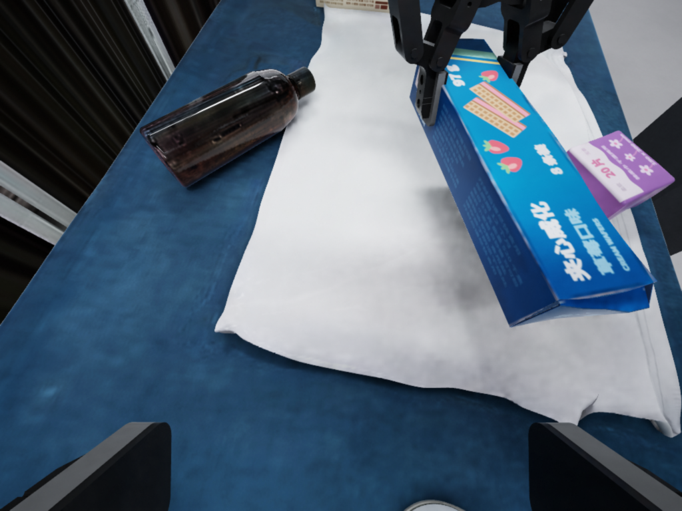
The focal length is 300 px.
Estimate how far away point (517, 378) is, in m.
0.236
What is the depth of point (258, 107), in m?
0.306
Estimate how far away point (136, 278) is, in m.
0.282
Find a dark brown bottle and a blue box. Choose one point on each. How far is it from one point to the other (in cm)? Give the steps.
Dark brown bottle: at (211, 132), depth ≈ 28.9 cm
Blue box: at (569, 257), depth ≈ 14.5 cm
Gap in the image plane ≈ 26.6 cm
Depth gap = 28.9 − 14.5 = 14.4 cm
Distance = √(gap in the image plane² + depth gap²) = √(26.6² + 14.4²) = 30.2 cm
